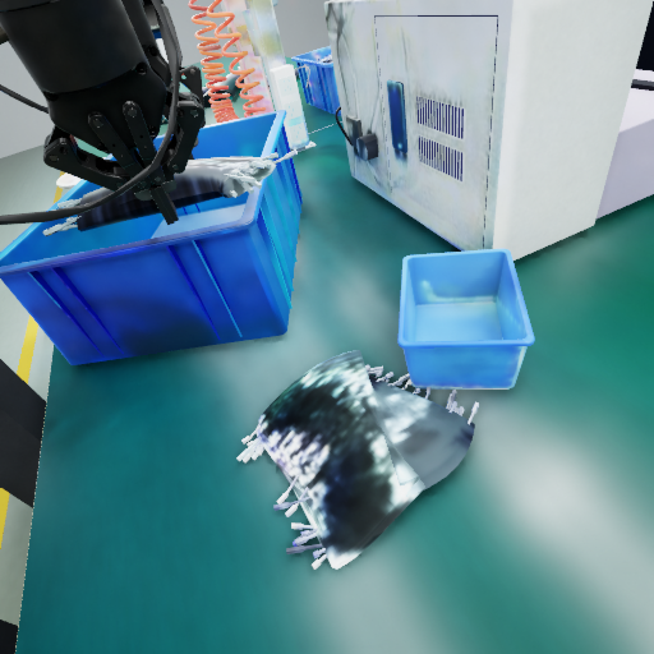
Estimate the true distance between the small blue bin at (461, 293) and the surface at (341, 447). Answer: 248mm
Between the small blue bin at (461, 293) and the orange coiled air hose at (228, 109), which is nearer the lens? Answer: the small blue bin
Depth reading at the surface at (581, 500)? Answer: 323mm
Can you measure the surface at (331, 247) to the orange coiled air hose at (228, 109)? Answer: 758mm
